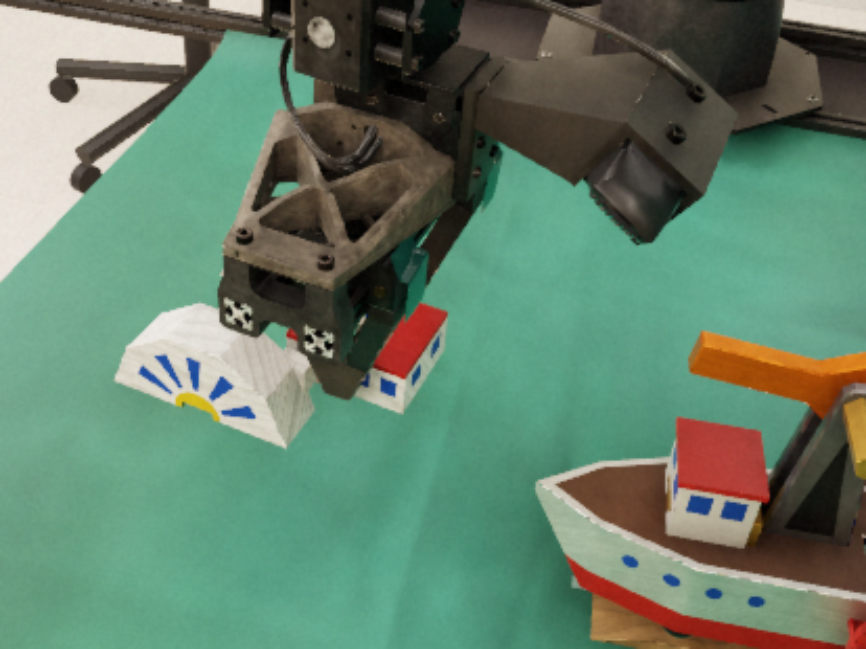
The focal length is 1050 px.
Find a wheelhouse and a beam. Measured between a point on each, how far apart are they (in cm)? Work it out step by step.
Wheelhouse: pixel (716, 499), depth ~ 37.0 cm
Beam: pixel (781, 373), depth ~ 35.2 cm
Difference across the image ~ 4.9 cm
Depth difference = 37.0 - 35.2 = 1.8 cm
Straight-line distance = sqrt(difference across the image**2 + depth difference**2) = sqrt(4.9**2 + 1.8**2) = 5.2 cm
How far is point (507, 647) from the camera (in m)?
0.40
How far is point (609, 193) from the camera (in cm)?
30.2
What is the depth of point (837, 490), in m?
0.37
